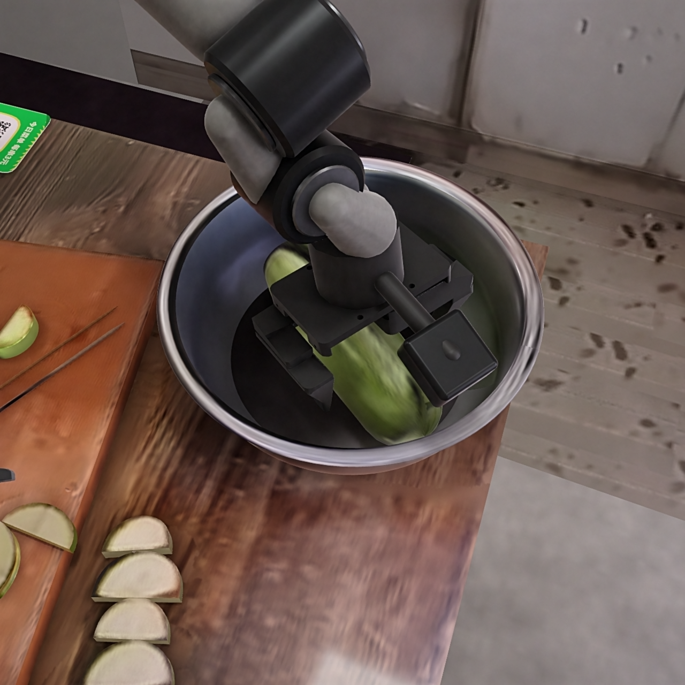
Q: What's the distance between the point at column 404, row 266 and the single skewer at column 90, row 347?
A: Around 25.2 centimetres.
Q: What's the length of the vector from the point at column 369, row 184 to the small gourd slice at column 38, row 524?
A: Looks like 35.0 centimetres.
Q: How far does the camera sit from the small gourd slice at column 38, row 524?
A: Estimated at 52.7 centimetres.
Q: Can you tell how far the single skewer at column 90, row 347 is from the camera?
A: Approximately 61.0 centimetres.
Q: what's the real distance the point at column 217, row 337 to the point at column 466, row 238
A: That's roughly 21.0 centimetres.
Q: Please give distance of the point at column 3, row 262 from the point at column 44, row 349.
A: Close to 9.7 centimetres.
